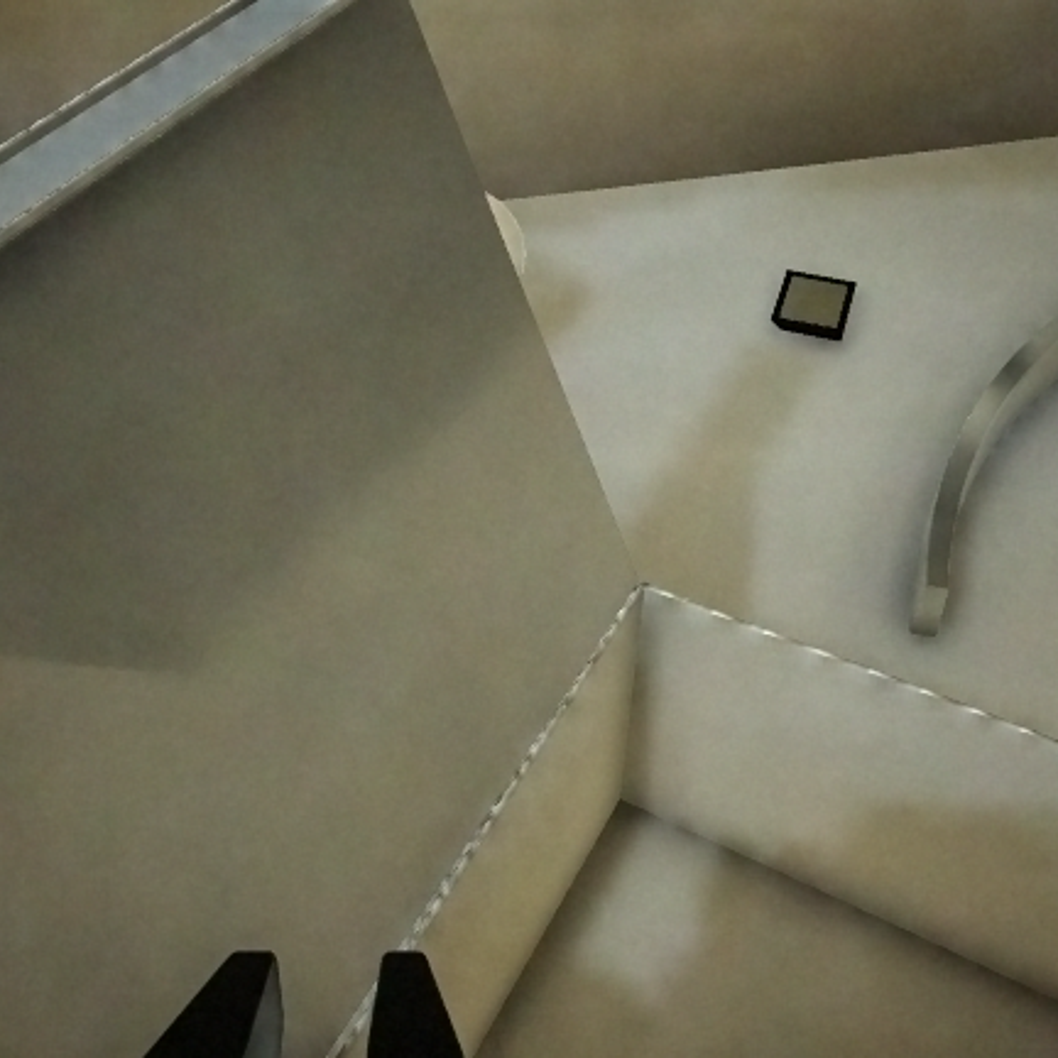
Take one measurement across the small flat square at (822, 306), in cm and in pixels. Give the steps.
Real size ~ 2.4 cm
Opposite edges: (779, 298), (849, 312)
Size in the image = sqrt((849 - 779)**2 + (312 - 298)**2) = 71 px
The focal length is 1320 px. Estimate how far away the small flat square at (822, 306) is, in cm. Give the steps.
Distance from the camera = focal length * real size / size in the image = 1320 * 2.4 / 71 = 44.6 cm
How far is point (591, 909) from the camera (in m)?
0.292
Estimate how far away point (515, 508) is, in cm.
22.4
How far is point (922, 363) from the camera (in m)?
0.423
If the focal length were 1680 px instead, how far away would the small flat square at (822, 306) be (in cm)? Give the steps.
Distance from the camera = focal length * real size / size in the image = 1680 * 2.4 / 71 = 56.8 cm
